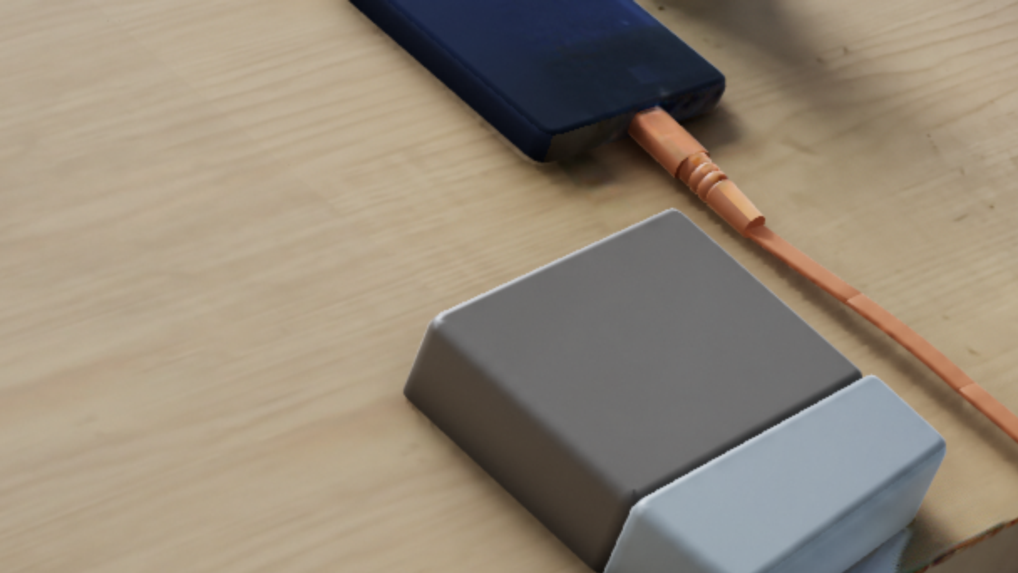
How wide does the grey block at (735, 423) measure?
9.9 centimetres
distance the grey block at (735, 423) and the orange cord at (700, 176)
12.3 centimetres
